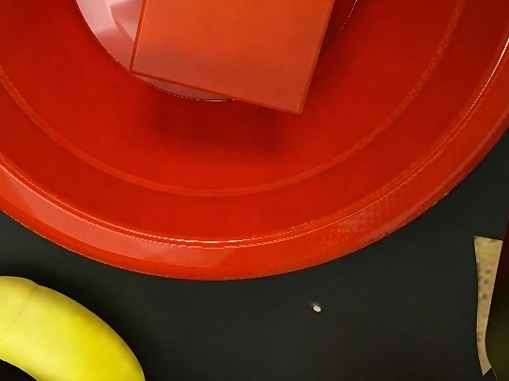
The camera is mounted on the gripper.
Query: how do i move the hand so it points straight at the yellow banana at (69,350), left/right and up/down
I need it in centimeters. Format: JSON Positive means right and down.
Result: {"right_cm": -5, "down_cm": 11}
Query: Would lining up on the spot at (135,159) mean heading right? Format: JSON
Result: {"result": false}
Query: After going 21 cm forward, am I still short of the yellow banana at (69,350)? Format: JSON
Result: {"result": false}
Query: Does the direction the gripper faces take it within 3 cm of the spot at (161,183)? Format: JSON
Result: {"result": false}
